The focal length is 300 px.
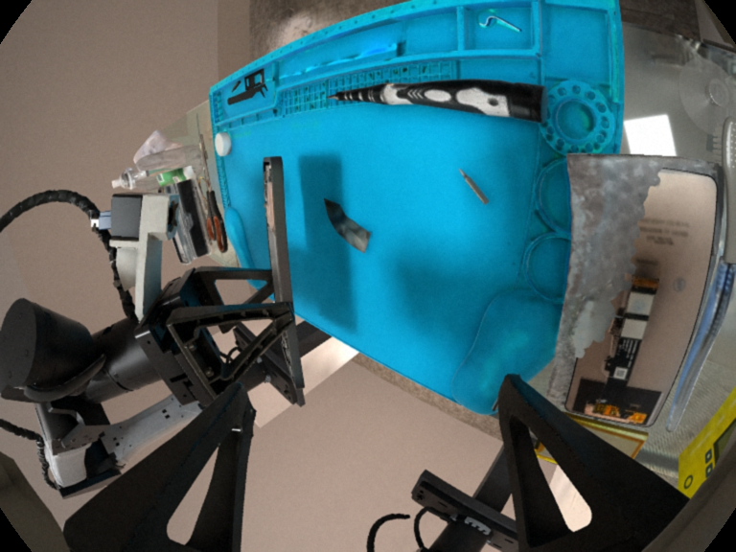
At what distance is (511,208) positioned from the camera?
156 millimetres

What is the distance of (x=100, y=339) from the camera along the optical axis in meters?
0.161

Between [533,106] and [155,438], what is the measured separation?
58.7cm

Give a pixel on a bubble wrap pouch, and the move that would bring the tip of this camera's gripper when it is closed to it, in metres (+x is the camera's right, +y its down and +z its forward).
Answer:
(595, 239), offset (0.113, -0.059, 0.026)

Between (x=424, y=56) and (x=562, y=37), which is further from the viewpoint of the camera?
(x=424, y=56)

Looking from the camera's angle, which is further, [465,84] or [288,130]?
[288,130]

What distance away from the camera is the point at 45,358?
0.314ft

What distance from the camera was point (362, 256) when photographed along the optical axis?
10.02 inches

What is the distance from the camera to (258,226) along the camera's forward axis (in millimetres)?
362

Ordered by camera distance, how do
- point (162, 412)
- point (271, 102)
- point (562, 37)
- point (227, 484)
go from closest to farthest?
point (227, 484), point (562, 37), point (271, 102), point (162, 412)

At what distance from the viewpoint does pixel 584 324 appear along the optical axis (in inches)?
5.54

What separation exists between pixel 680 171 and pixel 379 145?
7.44 inches

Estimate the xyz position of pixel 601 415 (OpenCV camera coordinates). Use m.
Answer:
(0.160, 0.095, 0.146)

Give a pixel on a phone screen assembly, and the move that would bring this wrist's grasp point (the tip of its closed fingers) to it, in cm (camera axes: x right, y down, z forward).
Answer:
(669, 292), offset (15.5, -3.2, 0.4)

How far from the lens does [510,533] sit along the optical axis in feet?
0.817

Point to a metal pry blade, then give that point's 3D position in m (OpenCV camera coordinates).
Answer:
(333,214), at (-0.030, -0.054, 0.255)

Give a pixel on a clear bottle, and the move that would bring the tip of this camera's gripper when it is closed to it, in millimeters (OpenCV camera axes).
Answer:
[161,172], offset (-329, -203, 280)

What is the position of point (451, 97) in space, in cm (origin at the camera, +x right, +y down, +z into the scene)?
(4.5, -9.6, 13.7)

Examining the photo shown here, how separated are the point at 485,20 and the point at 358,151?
0.131m

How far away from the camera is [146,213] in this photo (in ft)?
0.499

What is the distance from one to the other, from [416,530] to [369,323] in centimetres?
30.2
